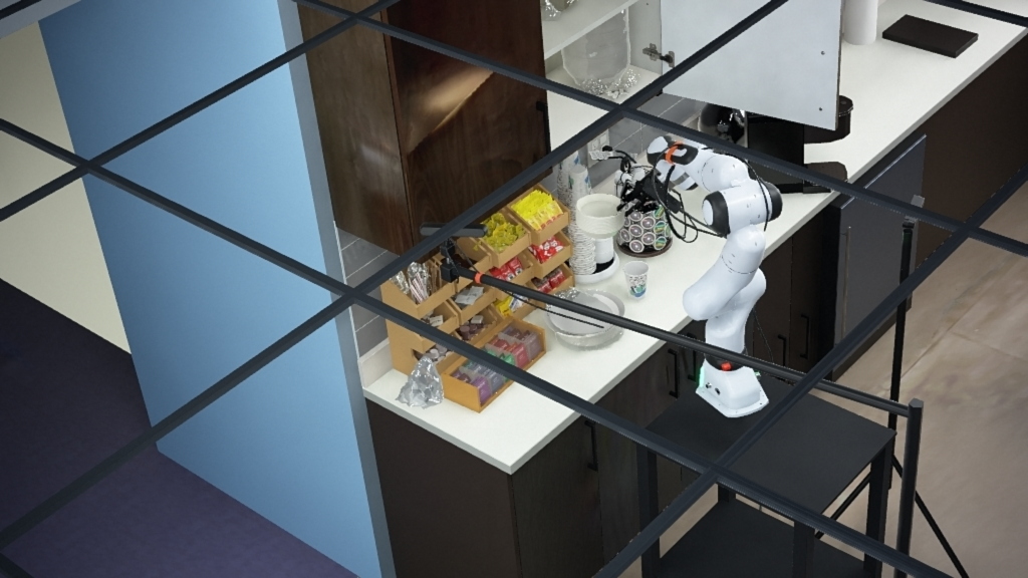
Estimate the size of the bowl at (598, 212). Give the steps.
True size ~ 14.4 cm
Edge pixels: (576, 216), (624, 216)
Size in the image = 624 - 576 = 48 px
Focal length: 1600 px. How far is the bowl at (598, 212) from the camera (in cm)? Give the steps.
Distance from the camera = focal length * true size / size in the image = 1600 * 14.4 / 48 = 480.0 cm
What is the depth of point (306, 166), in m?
4.459
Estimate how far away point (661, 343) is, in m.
5.083
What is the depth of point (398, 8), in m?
4.012
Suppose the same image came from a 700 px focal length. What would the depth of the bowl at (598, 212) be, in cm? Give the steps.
Distance from the camera = focal length * true size / size in the image = 700 * 14.4 / 48 = 210.0 cm
